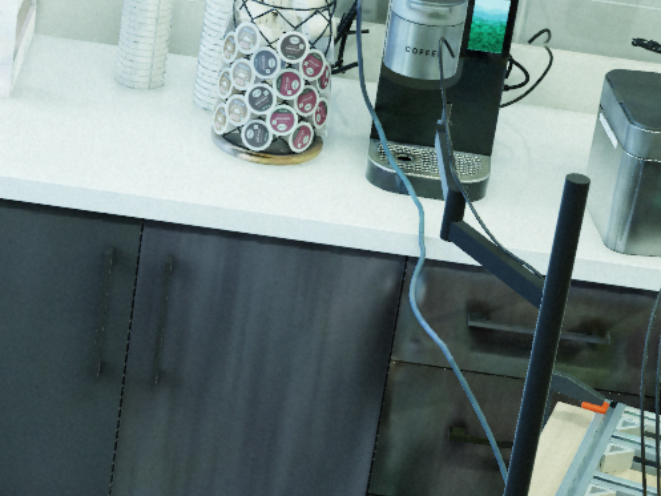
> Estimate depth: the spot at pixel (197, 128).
14.7 feet
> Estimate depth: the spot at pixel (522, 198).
14.5 feet
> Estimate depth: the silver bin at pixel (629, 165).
13.8 feet
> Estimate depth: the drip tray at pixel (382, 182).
14.3 feet
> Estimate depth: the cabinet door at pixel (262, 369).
14.3 feet
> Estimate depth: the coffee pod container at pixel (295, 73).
14.2 feet
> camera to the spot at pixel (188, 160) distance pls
14.3 feet
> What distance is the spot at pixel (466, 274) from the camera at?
14.0 feet
